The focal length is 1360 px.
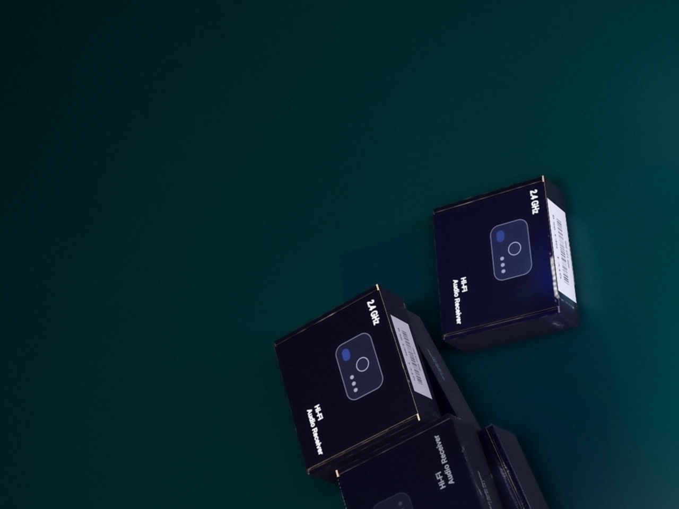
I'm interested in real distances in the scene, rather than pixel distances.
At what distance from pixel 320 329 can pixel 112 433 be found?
11.98 inches

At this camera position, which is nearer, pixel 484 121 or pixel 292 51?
pixel 484 121

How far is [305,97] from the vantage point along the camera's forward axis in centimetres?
118.2

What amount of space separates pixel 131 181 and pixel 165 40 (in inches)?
5.64

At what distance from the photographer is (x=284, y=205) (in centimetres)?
115.6

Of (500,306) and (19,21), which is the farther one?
(19,21)

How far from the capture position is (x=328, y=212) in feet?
3.703

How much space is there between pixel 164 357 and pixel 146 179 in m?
0.179

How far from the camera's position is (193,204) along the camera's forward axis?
3.983 ft

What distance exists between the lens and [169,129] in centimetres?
126.1

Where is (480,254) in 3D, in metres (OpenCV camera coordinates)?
(0.103, 0.000, 0.994)

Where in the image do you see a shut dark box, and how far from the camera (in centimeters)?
(484, 252), 99.2 centimeters

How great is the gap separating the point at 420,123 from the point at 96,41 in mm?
409

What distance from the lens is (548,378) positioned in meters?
0.973

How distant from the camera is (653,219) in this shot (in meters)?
0.968

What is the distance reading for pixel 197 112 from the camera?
4.093 feet

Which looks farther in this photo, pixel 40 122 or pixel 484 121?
pixel 40 122

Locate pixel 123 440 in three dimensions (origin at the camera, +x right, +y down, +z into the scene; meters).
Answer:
(-0.186, 0.160, 1.172)
